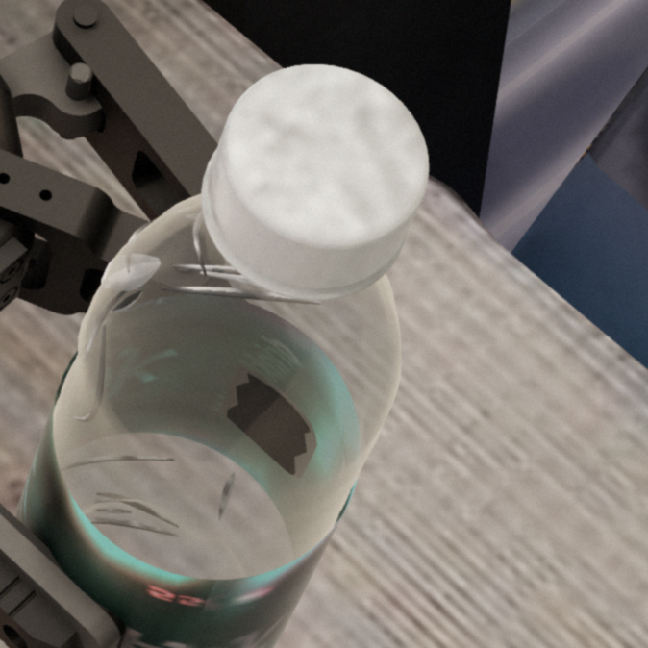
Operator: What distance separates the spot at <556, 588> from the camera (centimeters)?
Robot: Approximately 82.1 cm.
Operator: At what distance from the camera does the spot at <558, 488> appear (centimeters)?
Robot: Approximately 83.7 cm.
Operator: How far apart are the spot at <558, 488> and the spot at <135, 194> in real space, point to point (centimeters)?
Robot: Approximately 26.5 cm.
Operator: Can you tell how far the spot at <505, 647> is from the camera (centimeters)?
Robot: Approximately 81.1 cm.
